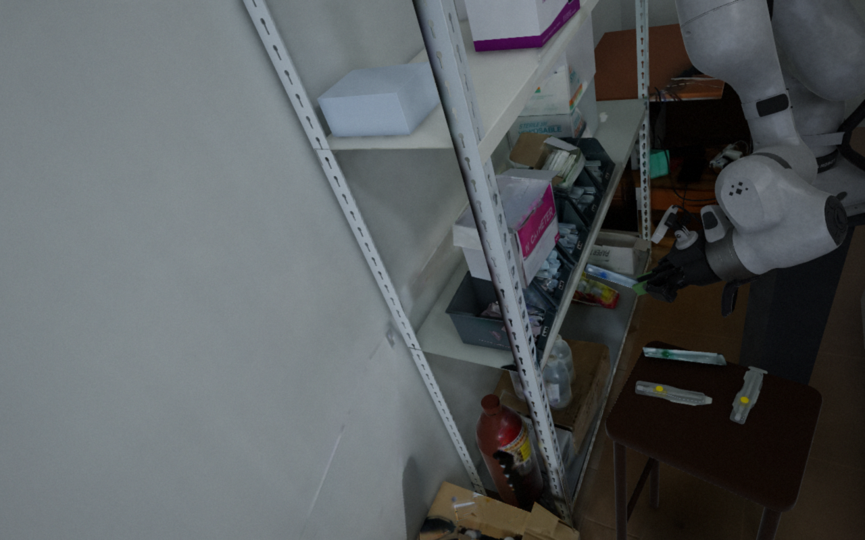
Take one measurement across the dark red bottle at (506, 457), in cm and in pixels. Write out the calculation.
Physical size ≈ 13.8 cm
Opposite edges: (486, 465), (533, 447)
Apparent size = sqrt((533 - 486)^2 + (465 - 447)^2) = 50 px
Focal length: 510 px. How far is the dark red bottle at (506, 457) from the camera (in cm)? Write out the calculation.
Distance from the camera = focal length * physical size / apparent size = 510 * 13.8 / 50 = 140.8 cm
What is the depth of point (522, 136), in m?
1.369
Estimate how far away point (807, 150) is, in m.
0.792
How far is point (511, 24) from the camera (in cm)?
92.8
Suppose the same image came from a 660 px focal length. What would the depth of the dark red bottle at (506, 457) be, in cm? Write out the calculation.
Distance from the camera = focal length * physical size / apparent size = 660 * 13.8 / 50 = 182.2 cm
